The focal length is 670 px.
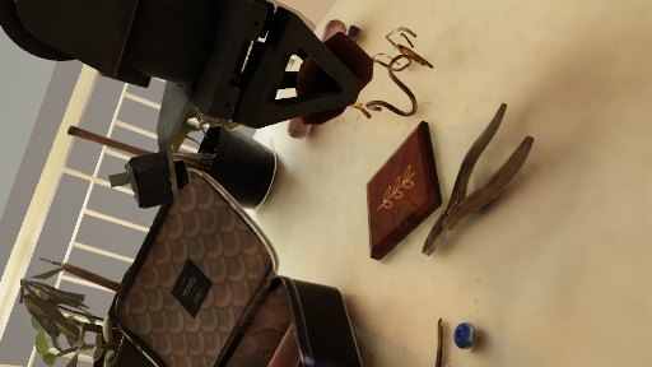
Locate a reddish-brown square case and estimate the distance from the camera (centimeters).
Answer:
(395, 199), 46.6 centimeters

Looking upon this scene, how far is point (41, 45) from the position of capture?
327 mm

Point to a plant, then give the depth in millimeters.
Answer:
[50, 317], 645 millimeters

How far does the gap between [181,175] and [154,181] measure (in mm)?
18

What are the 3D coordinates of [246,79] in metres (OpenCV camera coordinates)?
(-0.044, -0.058, 0.377)

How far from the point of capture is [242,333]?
0.532 m

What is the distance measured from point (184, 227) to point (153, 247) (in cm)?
4.3

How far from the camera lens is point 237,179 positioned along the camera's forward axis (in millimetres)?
724

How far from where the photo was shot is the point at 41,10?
0.314 metres

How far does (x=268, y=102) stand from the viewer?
1.235 ft

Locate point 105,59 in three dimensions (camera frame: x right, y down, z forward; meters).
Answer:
(-0.110, -0.062, 0.335)

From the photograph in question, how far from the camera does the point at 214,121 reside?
694mm

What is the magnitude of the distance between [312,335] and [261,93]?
169mm

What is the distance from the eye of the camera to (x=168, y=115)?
1.306 feet

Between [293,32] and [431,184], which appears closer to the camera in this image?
[293,32]

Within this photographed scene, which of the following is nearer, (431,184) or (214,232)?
(431,184)

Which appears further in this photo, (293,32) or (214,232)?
(214,232)

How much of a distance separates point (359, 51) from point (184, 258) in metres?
0.252

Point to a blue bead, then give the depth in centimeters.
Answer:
(461, 333), 35.3 centimeters

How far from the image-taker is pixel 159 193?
403 millimetres
